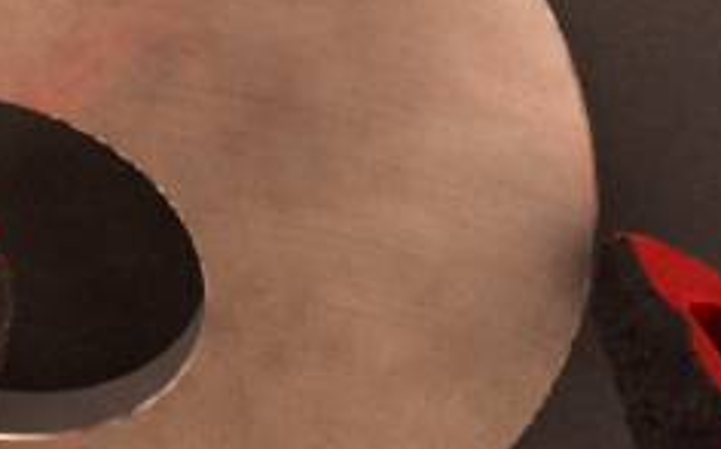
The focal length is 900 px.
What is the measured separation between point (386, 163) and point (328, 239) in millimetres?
12

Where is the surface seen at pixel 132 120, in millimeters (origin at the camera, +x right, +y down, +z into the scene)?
(-23, -10, 88)

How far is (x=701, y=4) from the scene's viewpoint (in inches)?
4.78

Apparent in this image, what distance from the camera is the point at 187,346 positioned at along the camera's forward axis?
0.368 feet

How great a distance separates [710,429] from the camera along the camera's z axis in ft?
0.252

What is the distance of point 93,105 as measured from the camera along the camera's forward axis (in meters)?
0.087

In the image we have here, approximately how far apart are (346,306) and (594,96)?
5.0 centimetres

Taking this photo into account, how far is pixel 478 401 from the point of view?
0.115m

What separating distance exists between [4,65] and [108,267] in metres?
0.064

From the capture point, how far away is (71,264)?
14.3 cm

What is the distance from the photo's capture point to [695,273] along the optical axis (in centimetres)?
9.3

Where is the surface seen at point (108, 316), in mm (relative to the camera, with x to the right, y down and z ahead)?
(-42, 15, 150)

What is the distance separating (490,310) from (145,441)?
48 millimetres

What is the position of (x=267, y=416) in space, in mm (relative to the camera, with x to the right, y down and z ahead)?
(-12, 24, 116)

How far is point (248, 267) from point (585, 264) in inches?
1.46

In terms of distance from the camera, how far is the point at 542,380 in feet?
0.373

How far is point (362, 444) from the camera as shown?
0.392ft
